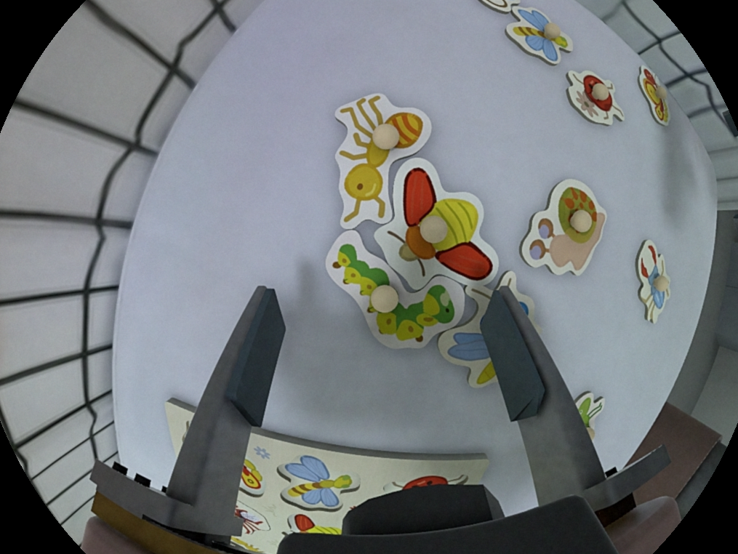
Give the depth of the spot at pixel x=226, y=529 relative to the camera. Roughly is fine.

It's 4 cm away.

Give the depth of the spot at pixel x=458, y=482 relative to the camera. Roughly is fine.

It's 14 cm away.

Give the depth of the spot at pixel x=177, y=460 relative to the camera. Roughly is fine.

It's 4 cm away.

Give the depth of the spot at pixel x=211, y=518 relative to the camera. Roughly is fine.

It's 4 cm away.

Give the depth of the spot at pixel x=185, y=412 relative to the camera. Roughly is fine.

It's 14 cm away.

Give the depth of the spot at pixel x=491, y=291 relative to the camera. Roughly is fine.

It's 13 cm away.

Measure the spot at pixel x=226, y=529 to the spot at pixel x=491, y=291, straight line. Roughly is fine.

About 14 cm.

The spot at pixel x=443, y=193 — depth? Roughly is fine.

It's roughly 12 cm from the lens.

